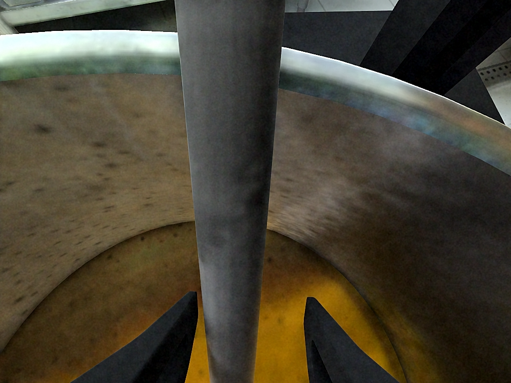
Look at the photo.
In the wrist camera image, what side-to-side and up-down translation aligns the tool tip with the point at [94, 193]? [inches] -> Left 3.5 inches, up 1.1 inches
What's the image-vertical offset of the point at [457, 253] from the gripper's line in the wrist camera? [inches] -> Up 0.5 inches
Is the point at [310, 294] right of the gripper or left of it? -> Right
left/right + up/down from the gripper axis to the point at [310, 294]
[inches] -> Right 2.0 inches, down 3.9 inches
